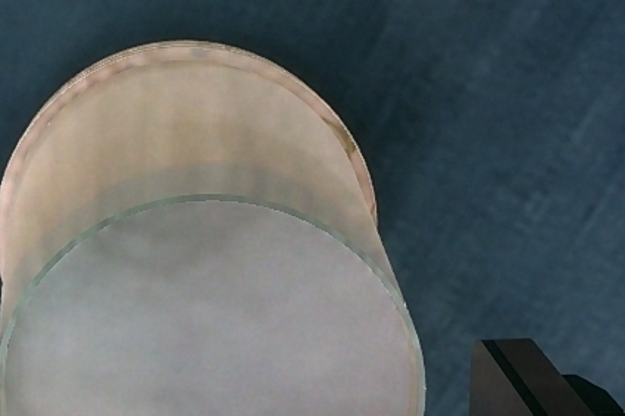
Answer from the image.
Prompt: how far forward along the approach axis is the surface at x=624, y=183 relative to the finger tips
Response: Something like 7.3 centimeters.

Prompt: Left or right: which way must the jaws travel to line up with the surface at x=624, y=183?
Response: Easy: right.

